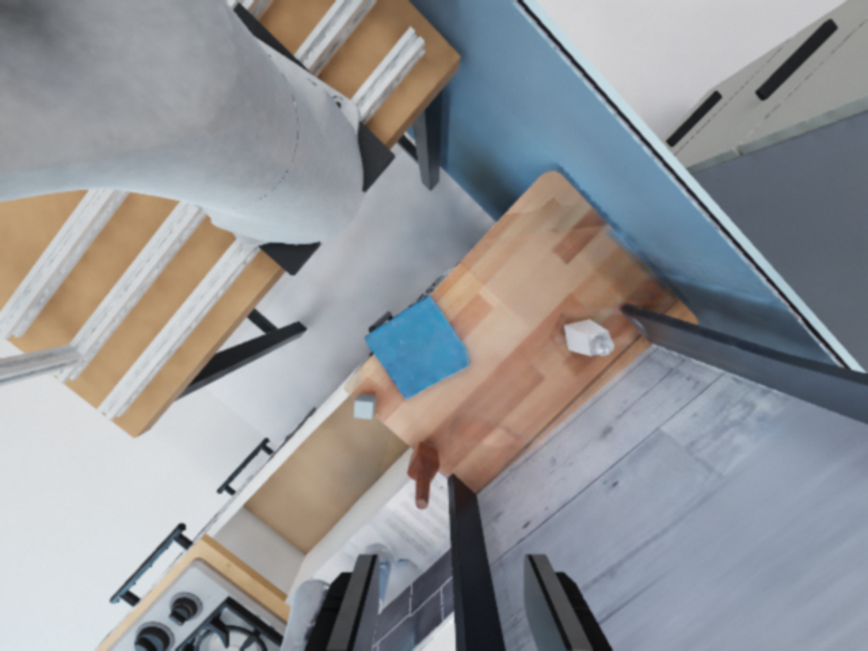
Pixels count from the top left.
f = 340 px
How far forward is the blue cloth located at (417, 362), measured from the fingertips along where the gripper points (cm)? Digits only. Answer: 33.5
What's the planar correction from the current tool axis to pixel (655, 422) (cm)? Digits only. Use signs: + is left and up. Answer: (-22.2, -1.5)
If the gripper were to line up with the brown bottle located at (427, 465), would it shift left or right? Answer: left
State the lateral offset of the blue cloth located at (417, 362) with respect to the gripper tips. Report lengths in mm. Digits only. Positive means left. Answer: 29
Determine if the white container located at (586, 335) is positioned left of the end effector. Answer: No
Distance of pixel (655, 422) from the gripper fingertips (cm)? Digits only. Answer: 32.3
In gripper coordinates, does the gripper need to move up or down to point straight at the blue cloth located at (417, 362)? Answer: up
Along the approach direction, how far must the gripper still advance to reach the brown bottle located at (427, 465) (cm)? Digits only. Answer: 30.8
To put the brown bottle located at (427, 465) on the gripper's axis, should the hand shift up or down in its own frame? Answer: down
